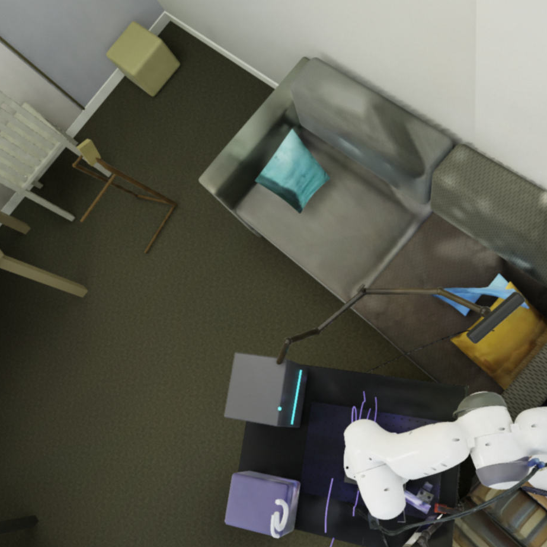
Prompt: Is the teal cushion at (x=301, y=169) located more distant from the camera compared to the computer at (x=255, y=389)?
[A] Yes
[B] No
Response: A

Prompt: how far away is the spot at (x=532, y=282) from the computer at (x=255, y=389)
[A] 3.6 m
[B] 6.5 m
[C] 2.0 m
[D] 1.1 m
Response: D

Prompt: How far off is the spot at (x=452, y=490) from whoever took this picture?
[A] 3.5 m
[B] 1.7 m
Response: B

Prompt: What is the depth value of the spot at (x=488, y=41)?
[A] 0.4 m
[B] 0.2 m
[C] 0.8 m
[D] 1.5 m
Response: D

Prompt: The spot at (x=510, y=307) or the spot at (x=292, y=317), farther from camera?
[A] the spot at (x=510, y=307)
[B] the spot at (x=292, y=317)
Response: B

